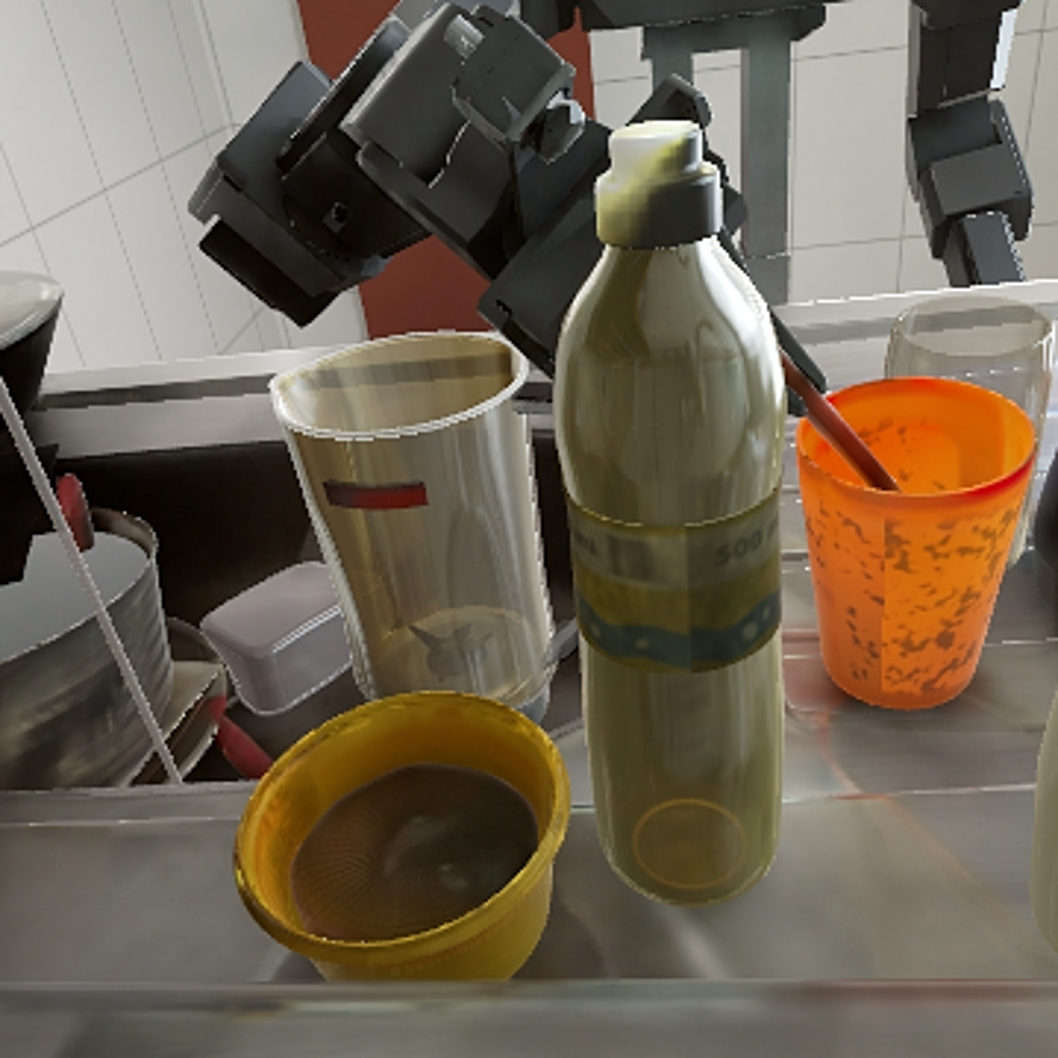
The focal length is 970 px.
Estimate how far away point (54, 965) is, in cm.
32.7
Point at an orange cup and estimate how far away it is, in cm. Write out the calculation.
Position in the image: (927, 621)
Edge pixels: (916, 376), (916, 708)
Size in the image = 708 - 376 = 332 px
Actual size ≈ 13.2 cm
Distance from the camera = focal length * actual size / size in the image = 970 * 13.2 / 332 = 38.6 cm
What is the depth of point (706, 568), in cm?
24.4
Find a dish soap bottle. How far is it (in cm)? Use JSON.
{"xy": [671, 380], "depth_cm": 21.9}
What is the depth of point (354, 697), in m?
0.681
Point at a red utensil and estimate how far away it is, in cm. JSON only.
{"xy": [830, 427], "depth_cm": 32.8}
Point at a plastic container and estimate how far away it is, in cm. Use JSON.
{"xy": [271, 633], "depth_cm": 65.9}
